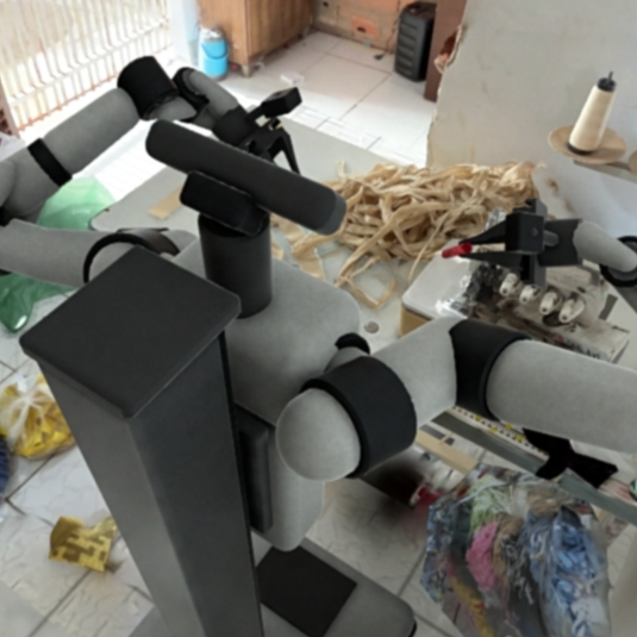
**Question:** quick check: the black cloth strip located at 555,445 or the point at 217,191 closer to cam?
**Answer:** The point at 217,191

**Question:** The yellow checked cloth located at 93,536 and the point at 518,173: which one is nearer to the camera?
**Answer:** The point at 518,173

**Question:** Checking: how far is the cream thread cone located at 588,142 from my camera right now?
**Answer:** 113.4cm

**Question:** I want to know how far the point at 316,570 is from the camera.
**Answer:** 139.0cm

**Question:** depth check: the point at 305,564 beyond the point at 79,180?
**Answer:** No

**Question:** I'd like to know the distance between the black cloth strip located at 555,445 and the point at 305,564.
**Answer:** 65.5cm

